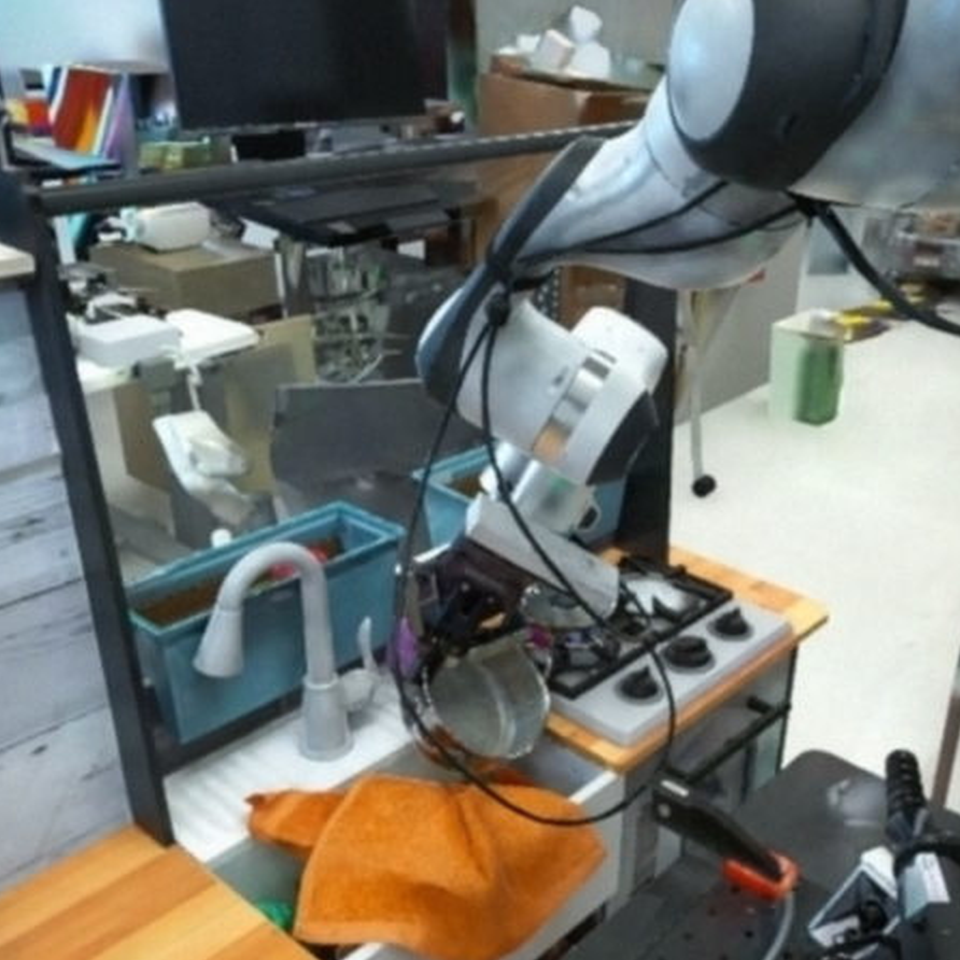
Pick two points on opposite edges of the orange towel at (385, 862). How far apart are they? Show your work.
Real span ≈ 25.8 cm
Edge pixels: (275, 845), (574, 892)
Apparent span = √((574 − 275)² + (892 − 845)²) = 303 px
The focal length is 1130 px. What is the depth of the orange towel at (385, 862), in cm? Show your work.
Distance = focal length × real span / apparent span = 1130 × 25.8 / 303 = 96.2 cm
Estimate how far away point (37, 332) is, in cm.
74.7
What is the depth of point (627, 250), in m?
0.65
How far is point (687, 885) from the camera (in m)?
0.70
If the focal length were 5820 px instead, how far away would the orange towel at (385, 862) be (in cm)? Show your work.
Distance = focal length × real span / apparent span = 5820 × 25.8 / 303 = 495.6 cm
